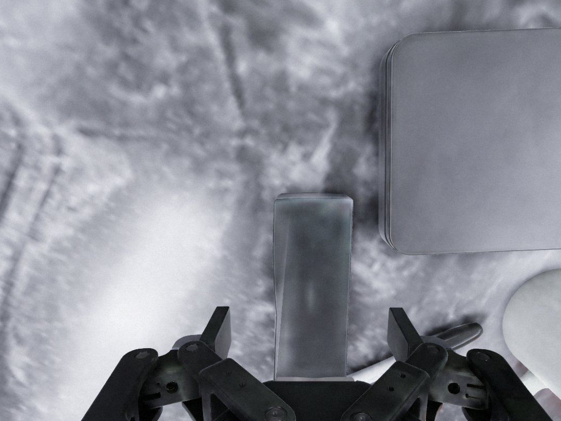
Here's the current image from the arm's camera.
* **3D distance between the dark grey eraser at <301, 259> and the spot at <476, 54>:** 6.0 inches
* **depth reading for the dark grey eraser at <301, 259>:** 8.0 inches
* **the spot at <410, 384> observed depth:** 4.3 inches
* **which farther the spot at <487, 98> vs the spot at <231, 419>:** The spot at <487, 98>
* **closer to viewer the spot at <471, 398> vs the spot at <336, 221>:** The spot at <471, 398>
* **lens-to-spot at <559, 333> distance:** 7.3 inches
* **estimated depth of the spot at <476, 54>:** 7.1 inches
